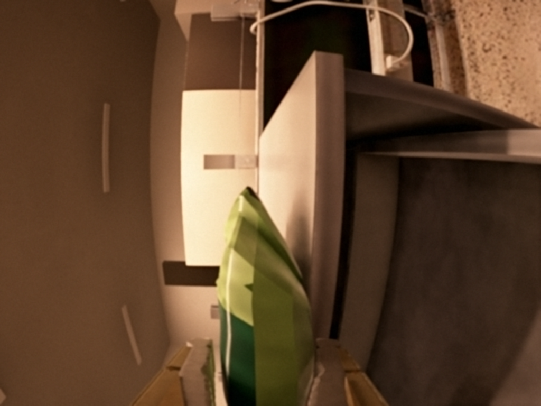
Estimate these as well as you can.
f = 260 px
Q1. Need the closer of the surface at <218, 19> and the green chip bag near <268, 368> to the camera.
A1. green chip bag near <268, 368>

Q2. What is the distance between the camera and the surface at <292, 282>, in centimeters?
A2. 14.5

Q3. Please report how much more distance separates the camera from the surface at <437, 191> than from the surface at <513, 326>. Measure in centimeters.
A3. 15.5

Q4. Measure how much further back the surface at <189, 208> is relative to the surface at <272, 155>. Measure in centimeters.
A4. 71.2

